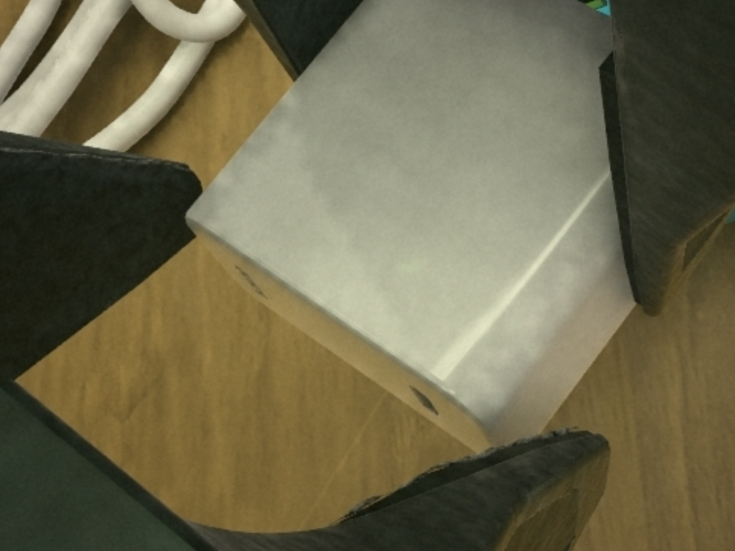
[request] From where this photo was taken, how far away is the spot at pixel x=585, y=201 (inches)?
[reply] Close to 6.5 in.
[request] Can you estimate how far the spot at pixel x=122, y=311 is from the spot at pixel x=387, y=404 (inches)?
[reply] I'd say 2.9 in.
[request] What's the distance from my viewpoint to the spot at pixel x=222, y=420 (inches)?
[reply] The spot at pixel x=222, y=420 sits about 12.2 in away.
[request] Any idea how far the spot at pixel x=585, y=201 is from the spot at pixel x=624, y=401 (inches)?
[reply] I'd say 5.1 in.
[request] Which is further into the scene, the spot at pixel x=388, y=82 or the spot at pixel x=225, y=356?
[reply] My answer is the spot at pixel x=225, y=356.
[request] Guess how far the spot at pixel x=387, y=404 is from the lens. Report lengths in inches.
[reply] Its depth is about 11.8 in.
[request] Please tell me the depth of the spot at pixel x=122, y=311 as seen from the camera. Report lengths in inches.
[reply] The spot at pixel x=122, y=311 sits about 12.9 in away.
